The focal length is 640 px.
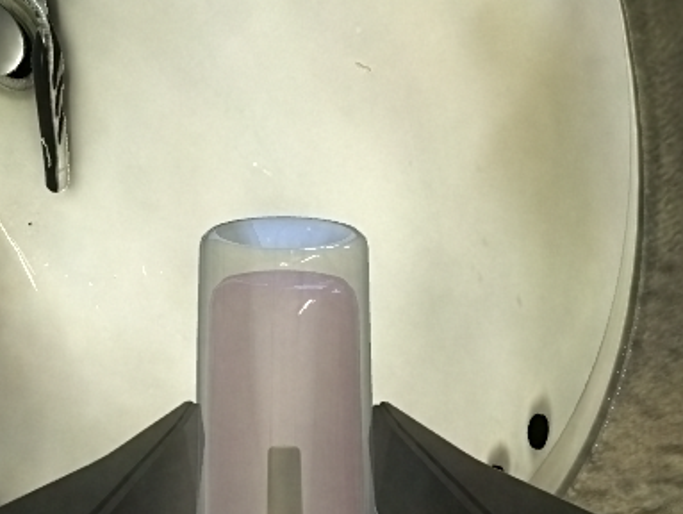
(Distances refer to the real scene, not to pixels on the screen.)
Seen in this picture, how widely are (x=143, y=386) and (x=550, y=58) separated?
30.9cm

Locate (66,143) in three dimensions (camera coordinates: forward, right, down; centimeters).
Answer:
(33.7, -15.0, -6.2)

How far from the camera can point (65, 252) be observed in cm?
38.4

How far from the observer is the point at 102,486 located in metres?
0.064

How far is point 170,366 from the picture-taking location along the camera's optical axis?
0.384 metres

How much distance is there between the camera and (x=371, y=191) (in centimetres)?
27.8

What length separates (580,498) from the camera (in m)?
0.169

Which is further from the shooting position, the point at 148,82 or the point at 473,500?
the point at 148,82

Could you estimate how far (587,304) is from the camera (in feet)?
0.609

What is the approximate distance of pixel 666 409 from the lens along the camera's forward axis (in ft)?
0.471

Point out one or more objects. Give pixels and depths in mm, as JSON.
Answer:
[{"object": "small translucent bottle", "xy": [279, 281], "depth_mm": 105}]

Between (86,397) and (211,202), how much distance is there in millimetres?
164

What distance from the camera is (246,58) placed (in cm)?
27.5

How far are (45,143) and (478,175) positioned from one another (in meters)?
0.229

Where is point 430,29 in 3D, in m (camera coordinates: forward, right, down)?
(0.217, 0.029, -0.075)

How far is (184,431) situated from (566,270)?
0.458 ft

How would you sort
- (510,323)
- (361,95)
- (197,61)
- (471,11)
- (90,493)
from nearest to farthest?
(90,493)
(471,11)
(510,323)
(361,95)
(197,61)

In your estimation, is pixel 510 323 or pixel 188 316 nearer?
pixel 510 323
